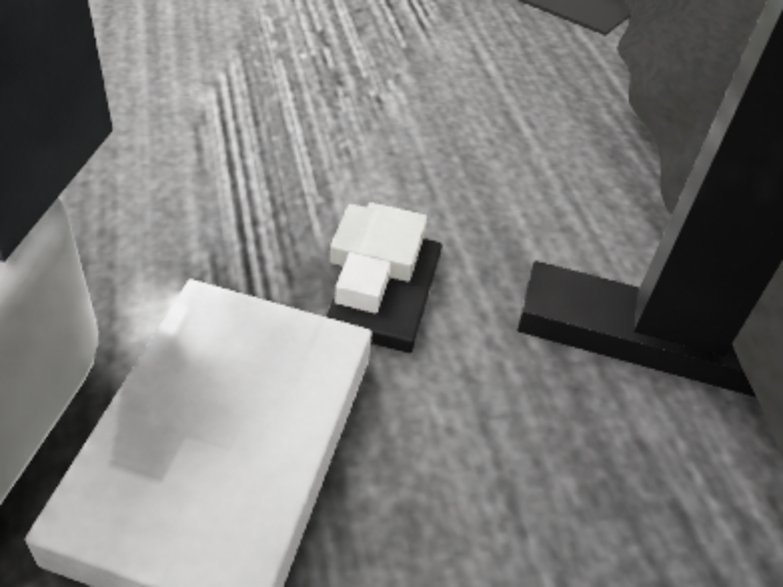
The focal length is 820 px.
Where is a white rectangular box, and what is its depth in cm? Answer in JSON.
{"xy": [253, 405], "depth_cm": 64.9}
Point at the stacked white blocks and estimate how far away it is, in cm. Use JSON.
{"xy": [381, 265], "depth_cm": 76.6}
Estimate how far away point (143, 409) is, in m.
0.64
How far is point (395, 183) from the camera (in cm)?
92.0
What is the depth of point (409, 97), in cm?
104.1
